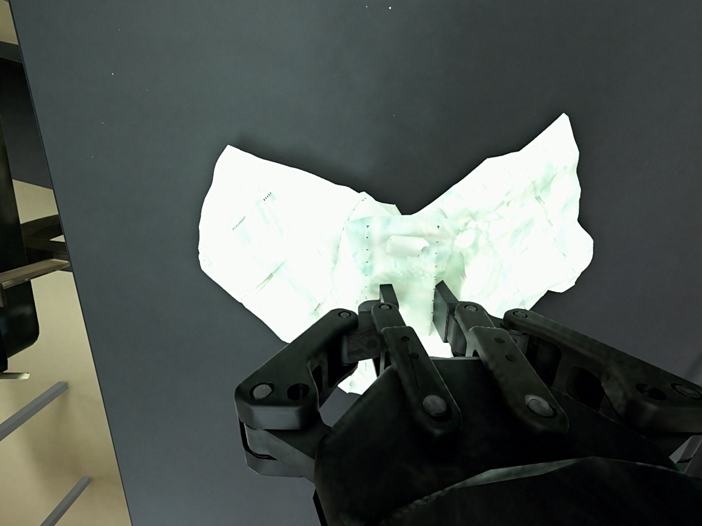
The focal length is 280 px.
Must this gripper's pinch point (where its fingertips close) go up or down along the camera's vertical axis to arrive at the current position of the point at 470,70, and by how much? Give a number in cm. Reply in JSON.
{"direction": "up", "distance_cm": 13.2}

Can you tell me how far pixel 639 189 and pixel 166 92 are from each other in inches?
12.28

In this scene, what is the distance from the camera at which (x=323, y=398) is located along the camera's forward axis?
0.105 meters

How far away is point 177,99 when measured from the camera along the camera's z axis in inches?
6.71

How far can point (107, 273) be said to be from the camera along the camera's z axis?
0.208 metres

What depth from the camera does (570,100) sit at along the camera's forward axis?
0.170 meters

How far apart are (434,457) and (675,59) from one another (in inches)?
10.16

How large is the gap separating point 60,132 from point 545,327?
289mm

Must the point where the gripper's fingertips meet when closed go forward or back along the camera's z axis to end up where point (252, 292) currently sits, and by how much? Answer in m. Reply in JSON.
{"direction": "forward", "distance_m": 0.031}

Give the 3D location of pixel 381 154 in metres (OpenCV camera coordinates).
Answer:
(0.020, -0.070, 0.181)

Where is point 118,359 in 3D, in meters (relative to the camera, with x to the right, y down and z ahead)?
(-0.195, 0.081, 0.233)

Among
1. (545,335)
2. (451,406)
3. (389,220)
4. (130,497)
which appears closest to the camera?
(451,406)

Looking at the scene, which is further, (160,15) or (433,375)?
(160,15)

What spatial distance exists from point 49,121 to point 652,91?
14.66 inches

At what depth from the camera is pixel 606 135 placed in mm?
177

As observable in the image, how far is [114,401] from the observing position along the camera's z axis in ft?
0.811

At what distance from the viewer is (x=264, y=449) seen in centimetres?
7.8

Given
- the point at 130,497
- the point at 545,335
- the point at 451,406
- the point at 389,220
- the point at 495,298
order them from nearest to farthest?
the point at 451,406
the point at 545,335
the point at 389,220
the point at 495,298
the point at 130,497

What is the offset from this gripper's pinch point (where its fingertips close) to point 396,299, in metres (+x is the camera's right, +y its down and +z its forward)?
(-0.013, 0.000, -0.034)

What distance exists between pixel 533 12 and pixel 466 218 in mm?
118

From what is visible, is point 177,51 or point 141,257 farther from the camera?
point 141,257

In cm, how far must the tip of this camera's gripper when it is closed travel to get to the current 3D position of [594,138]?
15.5

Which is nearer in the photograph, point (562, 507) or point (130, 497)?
point (562, 507)

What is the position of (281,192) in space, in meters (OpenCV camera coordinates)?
(-0.044, -0.045, 0.176)

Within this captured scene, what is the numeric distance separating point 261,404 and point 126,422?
0.279 metres

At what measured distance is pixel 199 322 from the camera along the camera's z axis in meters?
0.221

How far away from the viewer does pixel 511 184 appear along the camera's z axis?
0.168m
